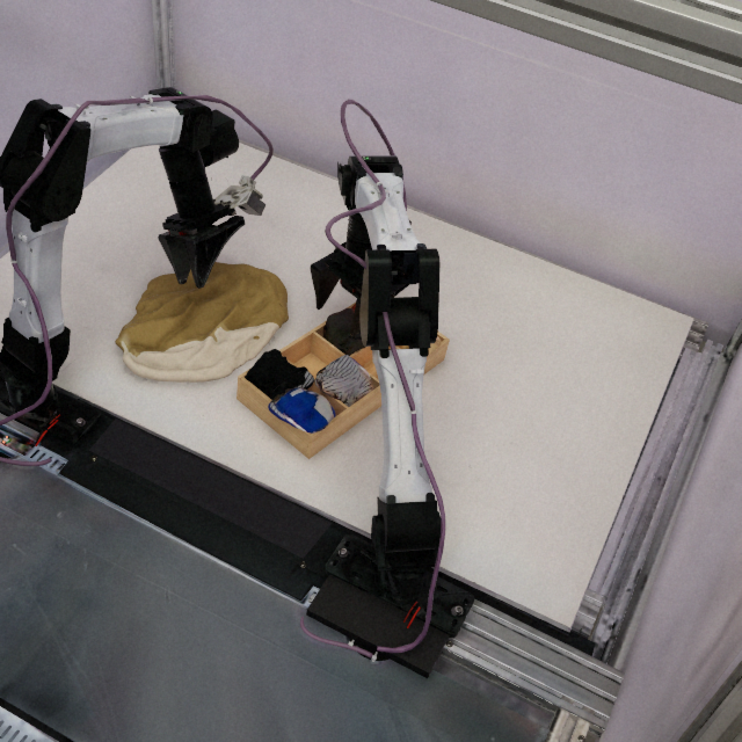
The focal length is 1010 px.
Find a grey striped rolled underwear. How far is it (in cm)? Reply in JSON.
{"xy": [357, 382], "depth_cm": 153.4}
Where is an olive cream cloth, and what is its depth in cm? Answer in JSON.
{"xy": [181, 333], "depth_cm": 161.3}
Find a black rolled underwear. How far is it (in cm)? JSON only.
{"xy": [273, 383], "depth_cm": 151.1}
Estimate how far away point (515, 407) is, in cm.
161.7
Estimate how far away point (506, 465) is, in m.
1.534
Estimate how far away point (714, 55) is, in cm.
42.9
